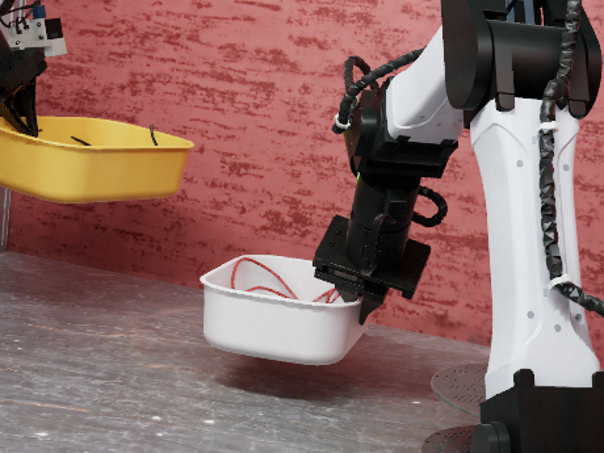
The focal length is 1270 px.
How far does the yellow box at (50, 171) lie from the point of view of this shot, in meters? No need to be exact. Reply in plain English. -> Around 1.3m.
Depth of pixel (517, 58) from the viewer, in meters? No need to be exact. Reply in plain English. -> Roughly 0.8m from the viewpoint.
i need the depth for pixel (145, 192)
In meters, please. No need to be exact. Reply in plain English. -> Roughly 1.4m.
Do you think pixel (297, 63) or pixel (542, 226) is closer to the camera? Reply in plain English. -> Should be pixel (542, 226).
